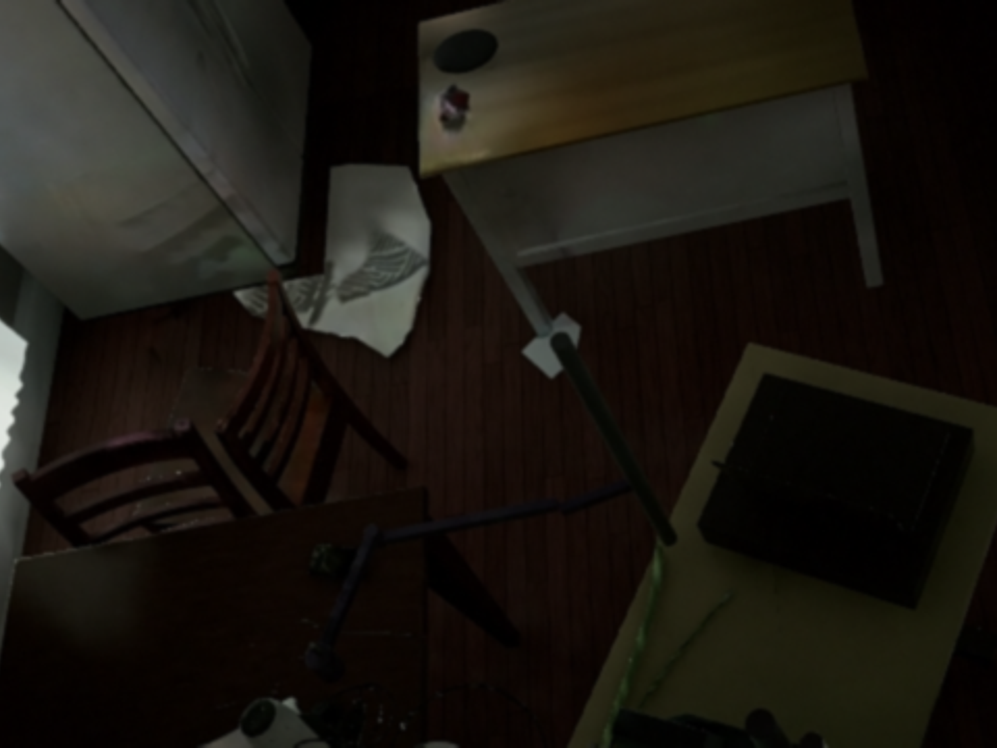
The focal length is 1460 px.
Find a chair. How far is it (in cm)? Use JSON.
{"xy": [67, 472], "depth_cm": 323.8}
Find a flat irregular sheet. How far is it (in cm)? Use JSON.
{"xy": [368, 308], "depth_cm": 441.1}
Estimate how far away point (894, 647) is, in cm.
273.5
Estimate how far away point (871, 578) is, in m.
2.718
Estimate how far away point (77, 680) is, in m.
3.143
